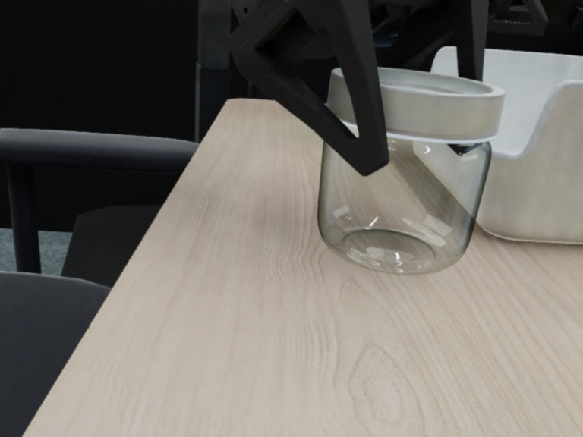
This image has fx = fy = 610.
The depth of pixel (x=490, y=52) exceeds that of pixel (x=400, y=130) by 27.1 cm.
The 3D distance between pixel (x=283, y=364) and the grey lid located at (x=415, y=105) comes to 11.4 cm.
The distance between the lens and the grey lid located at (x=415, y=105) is 24.4 cm.
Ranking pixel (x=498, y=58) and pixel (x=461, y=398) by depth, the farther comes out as pixel (x=498, y=58).
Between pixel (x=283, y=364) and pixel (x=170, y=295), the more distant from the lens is pixel (x=170, y=295).
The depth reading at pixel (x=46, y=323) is 52.3 cm.
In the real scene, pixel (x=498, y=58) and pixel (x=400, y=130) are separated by 31.9 cm, point to point.
